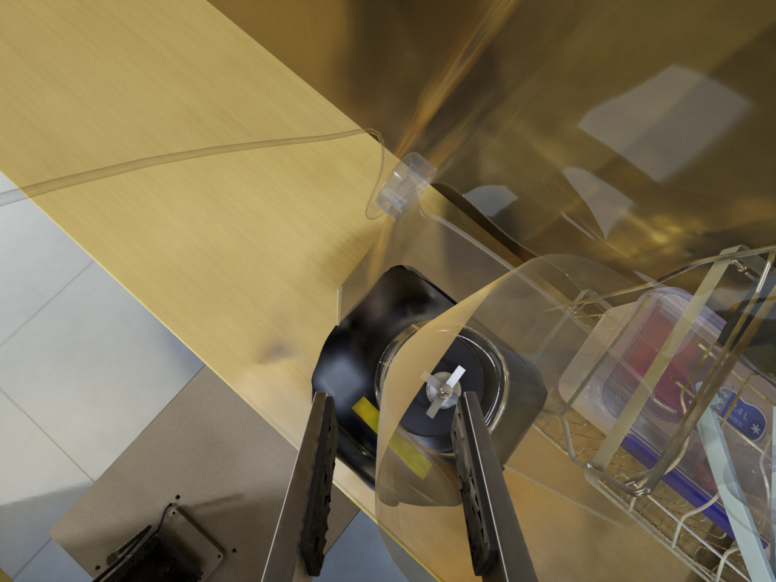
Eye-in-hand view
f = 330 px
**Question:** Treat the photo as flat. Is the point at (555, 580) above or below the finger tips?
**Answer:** below

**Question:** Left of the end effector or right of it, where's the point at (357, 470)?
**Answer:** left

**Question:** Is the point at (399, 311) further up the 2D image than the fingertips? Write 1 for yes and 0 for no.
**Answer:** 1

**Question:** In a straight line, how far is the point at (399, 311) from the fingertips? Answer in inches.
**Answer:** 8.9 inches

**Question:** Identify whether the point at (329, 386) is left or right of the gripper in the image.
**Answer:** left

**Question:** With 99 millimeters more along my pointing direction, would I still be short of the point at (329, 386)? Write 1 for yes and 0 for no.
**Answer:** 1

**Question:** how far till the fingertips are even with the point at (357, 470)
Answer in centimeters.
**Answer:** 9.3 centimeters

